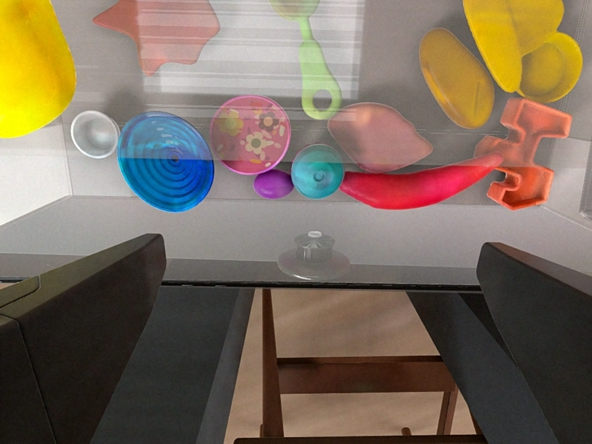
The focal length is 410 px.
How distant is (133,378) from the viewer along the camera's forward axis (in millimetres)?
449

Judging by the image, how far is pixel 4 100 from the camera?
0.404 ft

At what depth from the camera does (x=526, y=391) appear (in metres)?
0.470

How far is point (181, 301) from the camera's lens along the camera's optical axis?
61.5 cm

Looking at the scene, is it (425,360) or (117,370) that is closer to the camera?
(117,370)

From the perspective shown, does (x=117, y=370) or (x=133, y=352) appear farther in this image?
(x=133, y=352)

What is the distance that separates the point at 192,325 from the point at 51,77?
0.472 meters

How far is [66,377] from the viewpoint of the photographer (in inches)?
2.81

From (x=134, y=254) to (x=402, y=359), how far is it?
76.0 cm

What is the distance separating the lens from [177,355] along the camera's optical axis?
49.1 cm

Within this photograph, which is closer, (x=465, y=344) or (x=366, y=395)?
(x=465, y=344)

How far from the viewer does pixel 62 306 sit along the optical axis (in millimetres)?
69

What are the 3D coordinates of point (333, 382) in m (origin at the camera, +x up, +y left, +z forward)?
(-0.306, -0.071, 0.773)

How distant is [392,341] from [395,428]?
0.950ft

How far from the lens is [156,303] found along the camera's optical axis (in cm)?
60.7

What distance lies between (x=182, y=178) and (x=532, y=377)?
20.5cm

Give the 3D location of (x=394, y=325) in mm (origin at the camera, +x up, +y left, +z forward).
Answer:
(-269, -255, 1049)

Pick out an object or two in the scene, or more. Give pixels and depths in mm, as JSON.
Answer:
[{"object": "purple toy plum", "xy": [278, 179], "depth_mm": 245}]
